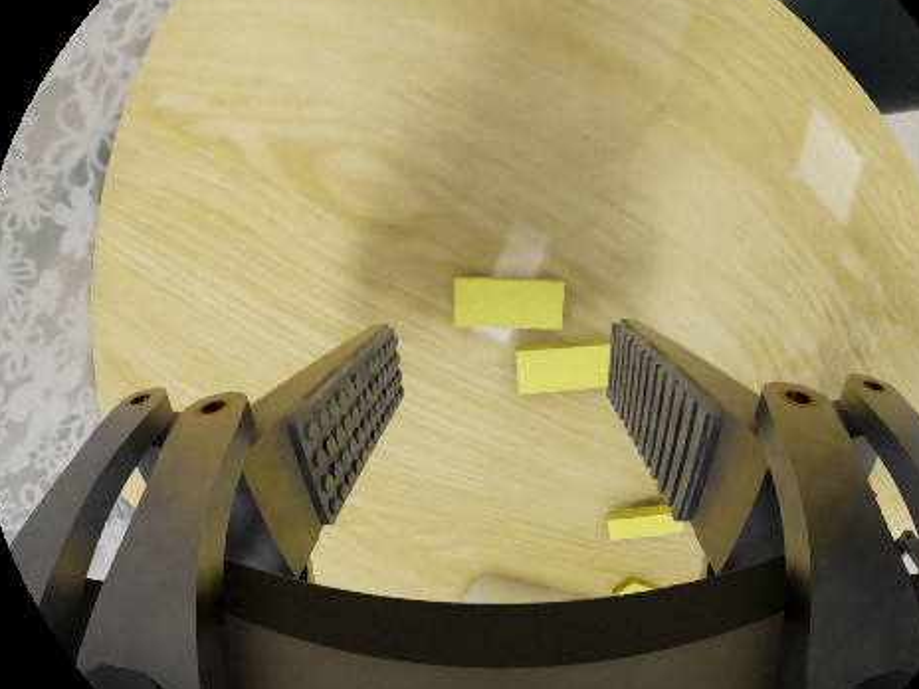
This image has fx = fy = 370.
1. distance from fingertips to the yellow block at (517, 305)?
5.0 cm
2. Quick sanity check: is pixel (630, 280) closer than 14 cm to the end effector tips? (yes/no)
yes
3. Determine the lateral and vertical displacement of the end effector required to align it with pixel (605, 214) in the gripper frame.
right: 4.2 cm and up: 4.4 cm
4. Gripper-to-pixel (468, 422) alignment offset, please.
left: 1.8 cm and down: 5.4 cm
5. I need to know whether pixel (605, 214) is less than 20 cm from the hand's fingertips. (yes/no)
yes
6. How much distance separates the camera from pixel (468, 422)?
17.5 cm
